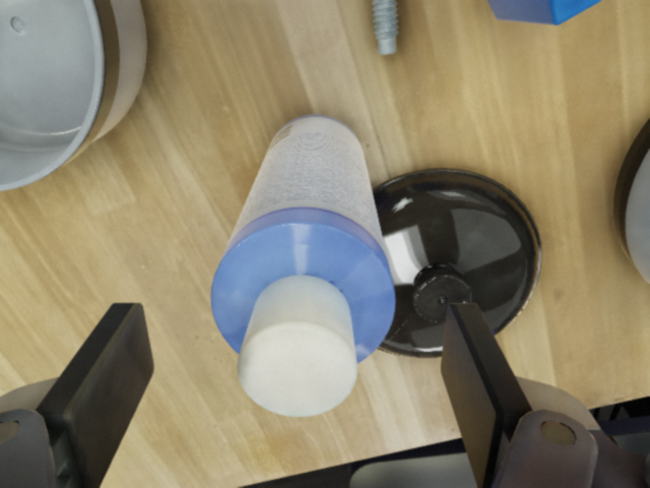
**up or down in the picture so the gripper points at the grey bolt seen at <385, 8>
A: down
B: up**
B

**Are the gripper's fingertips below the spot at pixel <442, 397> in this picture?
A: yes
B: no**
B

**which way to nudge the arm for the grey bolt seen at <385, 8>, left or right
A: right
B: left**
A

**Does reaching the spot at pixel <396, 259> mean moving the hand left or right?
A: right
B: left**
A

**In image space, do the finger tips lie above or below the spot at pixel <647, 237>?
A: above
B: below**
B

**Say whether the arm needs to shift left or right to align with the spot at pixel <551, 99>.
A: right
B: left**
A

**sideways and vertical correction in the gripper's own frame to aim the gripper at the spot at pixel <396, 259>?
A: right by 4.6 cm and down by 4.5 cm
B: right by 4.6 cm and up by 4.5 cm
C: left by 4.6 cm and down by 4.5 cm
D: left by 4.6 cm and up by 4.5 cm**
A

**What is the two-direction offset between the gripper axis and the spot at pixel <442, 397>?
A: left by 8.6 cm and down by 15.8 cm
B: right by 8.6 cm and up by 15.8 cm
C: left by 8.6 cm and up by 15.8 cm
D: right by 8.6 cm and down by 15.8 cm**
D

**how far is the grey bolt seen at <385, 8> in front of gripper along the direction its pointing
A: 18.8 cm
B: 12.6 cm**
B

